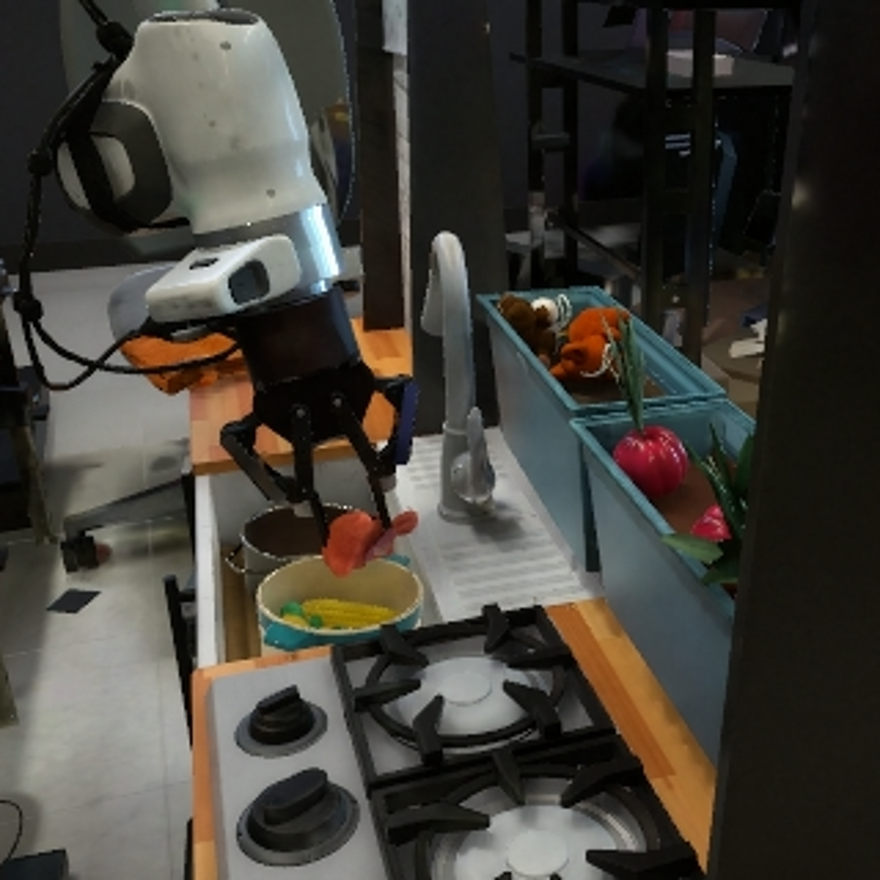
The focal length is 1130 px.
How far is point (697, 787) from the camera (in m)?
0.614
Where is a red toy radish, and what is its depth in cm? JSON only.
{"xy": [650, 449], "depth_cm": 61.4}
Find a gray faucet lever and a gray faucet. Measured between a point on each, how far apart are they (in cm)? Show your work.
Gray faucet lever: pixel (477, 482), depth ≈ 84.2 cm
Gray faucet: pixel (446, 287), depth ≈ 84.1 cm
Offset in the image plane ≈ 14.7 cm
Depth offset = 84.2 − 84.1 = 0.1 cm
Straight-line distance = √(offset in the image plane² + depth offset²) = √(14.7² + 0.1²) = 14.7 cm
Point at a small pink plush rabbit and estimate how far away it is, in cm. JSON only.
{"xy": [347, 551], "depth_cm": 78.6}
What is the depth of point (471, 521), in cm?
89.7
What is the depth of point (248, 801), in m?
0.584
